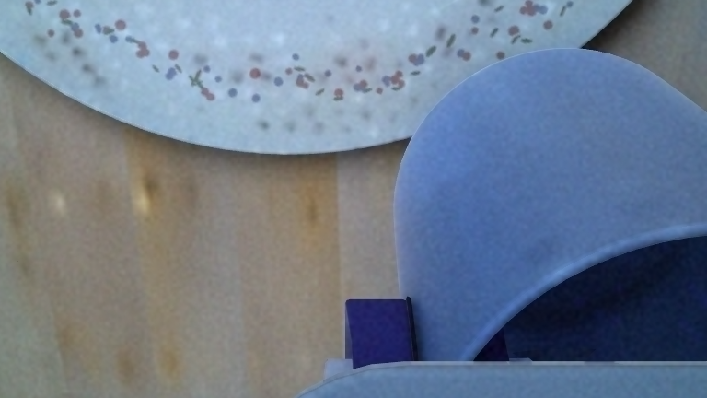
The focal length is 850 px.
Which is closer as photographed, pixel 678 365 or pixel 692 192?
pixel 678 365

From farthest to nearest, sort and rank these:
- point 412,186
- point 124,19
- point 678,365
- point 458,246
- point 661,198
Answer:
point 124,19 > point 412,186 > point 458,246 > point 661,198 > point 678,365

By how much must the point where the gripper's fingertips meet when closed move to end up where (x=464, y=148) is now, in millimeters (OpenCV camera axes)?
(10, -36, 9)

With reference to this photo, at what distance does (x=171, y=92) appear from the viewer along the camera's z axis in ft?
0.853

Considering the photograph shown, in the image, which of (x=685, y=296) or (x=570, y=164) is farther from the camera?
(x=685, y=296)

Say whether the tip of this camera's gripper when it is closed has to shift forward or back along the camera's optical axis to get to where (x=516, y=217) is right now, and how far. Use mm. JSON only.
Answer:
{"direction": "back", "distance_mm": 26}

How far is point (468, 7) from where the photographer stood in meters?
0.252

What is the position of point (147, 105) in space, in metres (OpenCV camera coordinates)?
(-0.063, -0.029, 0.260)

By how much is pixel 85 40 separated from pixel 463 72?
0.372ft

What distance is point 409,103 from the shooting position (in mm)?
260

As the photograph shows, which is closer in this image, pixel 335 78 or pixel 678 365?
pixel 678 365

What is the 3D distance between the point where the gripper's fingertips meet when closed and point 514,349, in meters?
0.069

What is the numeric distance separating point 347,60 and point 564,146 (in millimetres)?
123

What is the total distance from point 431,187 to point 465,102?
0.027m

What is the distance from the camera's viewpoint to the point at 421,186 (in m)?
0.179

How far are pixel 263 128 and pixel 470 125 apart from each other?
10.1 centimetres

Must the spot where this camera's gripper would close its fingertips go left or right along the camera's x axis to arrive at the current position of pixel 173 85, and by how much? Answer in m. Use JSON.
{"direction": "left", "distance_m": 0.067}

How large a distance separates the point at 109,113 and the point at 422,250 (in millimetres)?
138

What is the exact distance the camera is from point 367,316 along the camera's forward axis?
14.9cm

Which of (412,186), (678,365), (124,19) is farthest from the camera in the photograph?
(124,19)

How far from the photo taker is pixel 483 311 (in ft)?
0.402

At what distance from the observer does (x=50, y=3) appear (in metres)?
0.250

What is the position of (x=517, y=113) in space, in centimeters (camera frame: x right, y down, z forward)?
(3.2, -1.7, 16.7)

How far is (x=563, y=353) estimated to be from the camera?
218 mm

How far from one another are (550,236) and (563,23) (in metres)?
0.141

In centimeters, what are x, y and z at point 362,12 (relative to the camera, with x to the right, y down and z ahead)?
(0.3, -5.6, 25.7)

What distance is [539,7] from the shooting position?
0.249 m
